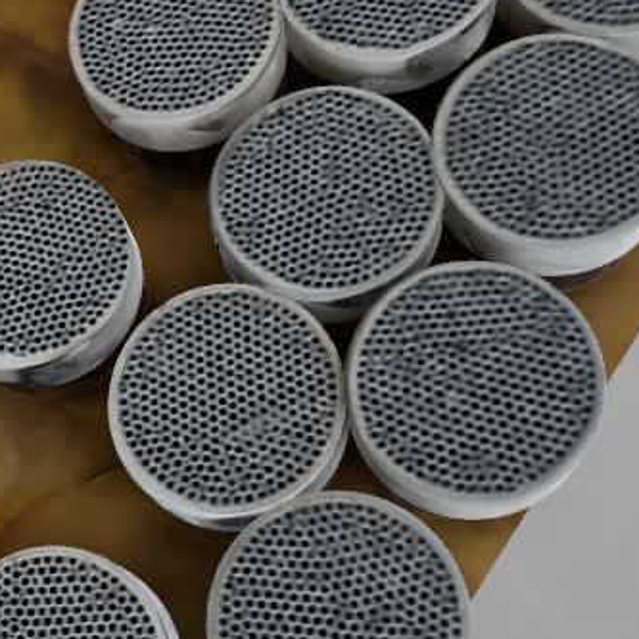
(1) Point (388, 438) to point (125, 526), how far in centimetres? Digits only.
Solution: 11.4
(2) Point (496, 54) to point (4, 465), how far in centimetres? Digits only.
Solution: 24.2
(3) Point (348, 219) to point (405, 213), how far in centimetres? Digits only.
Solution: 2.0
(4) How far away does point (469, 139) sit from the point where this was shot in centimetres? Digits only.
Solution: 43.7
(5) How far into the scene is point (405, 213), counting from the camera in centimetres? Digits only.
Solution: 43.1
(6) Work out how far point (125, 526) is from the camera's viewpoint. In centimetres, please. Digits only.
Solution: 45.1
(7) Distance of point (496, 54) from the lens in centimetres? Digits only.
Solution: 44.6
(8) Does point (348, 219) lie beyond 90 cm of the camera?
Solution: No
